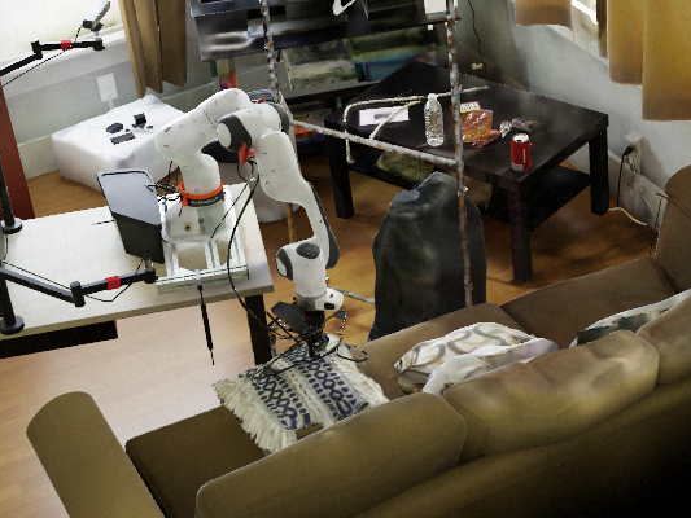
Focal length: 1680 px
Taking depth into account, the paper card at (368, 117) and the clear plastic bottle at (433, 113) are 0.38 m apart.
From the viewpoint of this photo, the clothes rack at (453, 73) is 5.00 m away.
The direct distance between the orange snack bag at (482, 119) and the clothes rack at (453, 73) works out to 1.08 m.
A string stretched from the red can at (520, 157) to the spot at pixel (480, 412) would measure 1.82 m.
